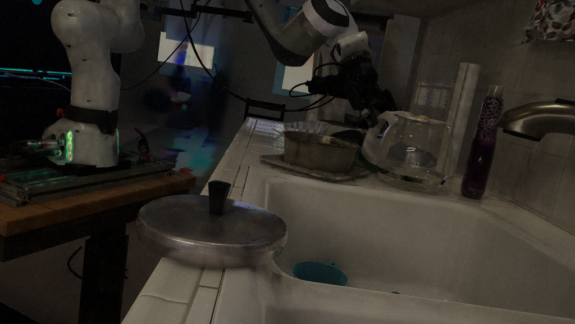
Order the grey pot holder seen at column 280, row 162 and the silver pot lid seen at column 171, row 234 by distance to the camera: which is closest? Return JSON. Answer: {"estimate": "silver pot lid"}
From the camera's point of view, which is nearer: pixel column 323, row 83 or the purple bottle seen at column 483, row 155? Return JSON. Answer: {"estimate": "purple bottle seen at column 483, row 155"}
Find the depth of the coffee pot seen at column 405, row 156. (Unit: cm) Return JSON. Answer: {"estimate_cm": 87.2}
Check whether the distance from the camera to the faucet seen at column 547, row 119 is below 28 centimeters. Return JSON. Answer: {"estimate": false}
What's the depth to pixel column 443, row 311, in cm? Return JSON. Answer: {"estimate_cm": 46.2}
